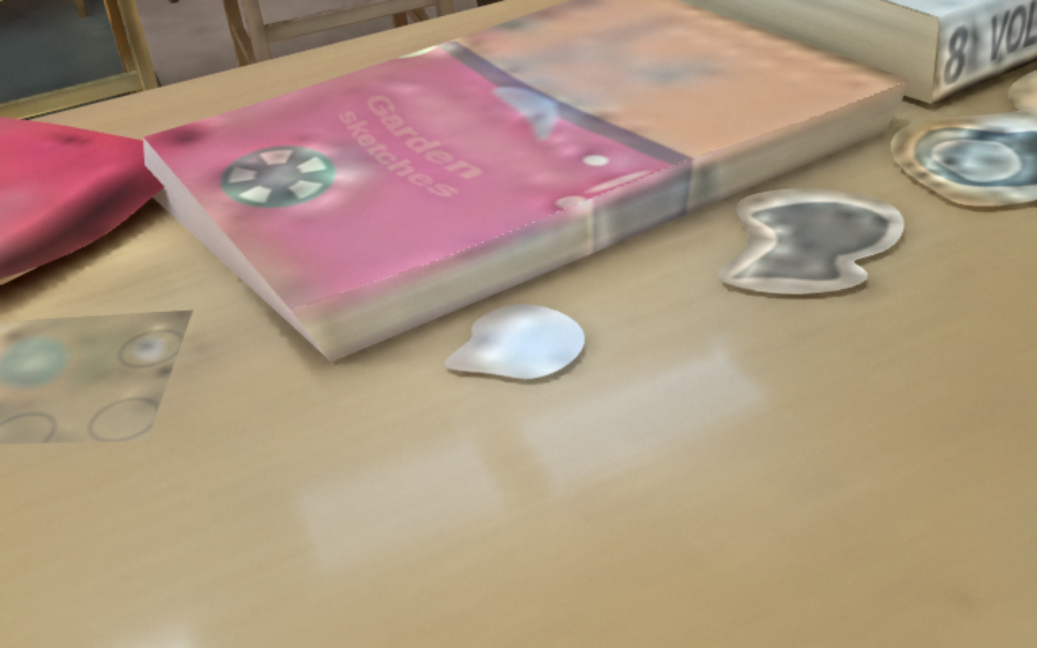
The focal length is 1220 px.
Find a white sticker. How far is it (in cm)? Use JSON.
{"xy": [519, 335], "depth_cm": 34.7}
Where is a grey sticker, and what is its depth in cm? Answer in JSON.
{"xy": [820, 236], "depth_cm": 37.5}
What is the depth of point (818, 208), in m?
0.390
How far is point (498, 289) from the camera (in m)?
0.370
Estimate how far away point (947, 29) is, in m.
0.438
